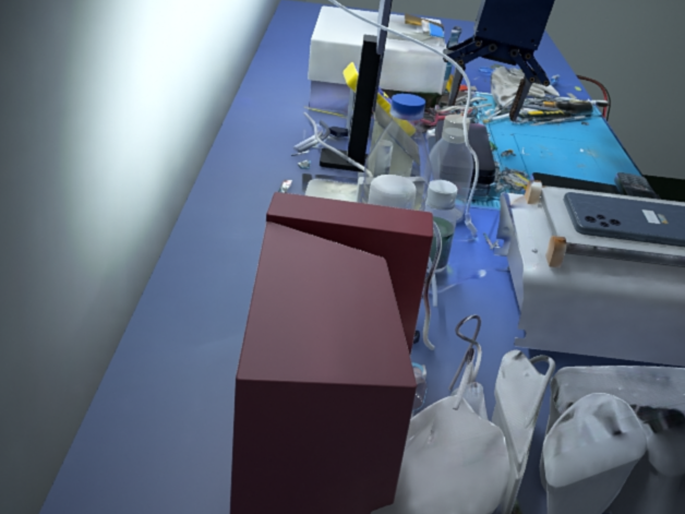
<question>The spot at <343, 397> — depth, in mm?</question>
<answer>455 millimeters</answer>
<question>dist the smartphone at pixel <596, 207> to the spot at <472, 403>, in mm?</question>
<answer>261 millimeters</answer>
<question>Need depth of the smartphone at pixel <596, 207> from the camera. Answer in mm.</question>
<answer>756 millimeters</answer>
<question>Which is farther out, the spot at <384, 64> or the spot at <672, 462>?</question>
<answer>the spot at <384, 64></answer>
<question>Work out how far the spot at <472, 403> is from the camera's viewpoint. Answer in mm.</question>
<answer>609 millimeters</answer>
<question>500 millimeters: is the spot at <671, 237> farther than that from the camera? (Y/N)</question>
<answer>Y</answer>
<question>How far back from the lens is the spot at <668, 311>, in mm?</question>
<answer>705 millimeters</answer>
